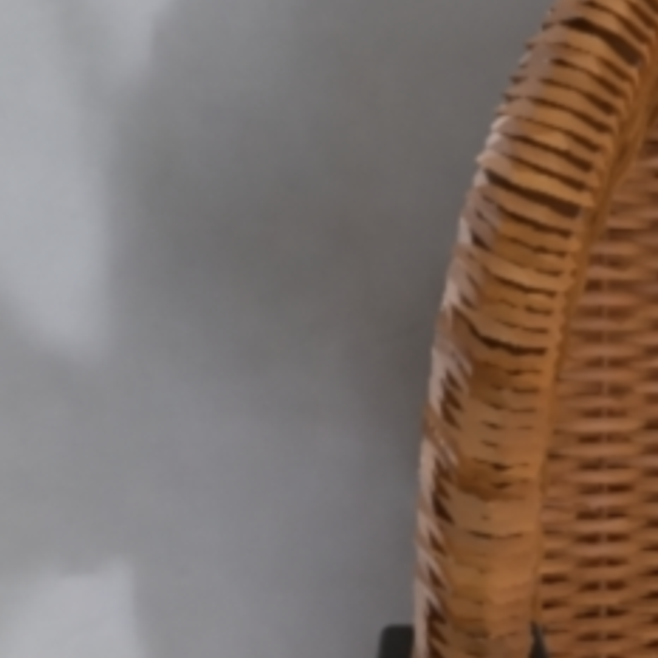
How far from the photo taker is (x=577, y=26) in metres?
0.136

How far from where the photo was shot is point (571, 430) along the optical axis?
230mm

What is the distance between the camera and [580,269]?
0.225 meters

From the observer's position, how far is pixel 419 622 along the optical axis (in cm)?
15.2

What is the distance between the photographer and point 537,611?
0.225 meters

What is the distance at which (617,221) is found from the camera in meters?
0.229

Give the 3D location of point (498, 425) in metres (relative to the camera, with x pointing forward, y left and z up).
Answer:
(0.134, -0.020, -0.011)

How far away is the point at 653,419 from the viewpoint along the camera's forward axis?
0.236 m

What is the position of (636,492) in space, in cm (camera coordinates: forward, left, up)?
(23.4, -6.4, -3.4)

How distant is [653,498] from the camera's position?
238mm

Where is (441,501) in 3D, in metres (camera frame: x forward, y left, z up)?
(0.139, -0.014, -0.021)

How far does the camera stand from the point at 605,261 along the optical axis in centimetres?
23.0
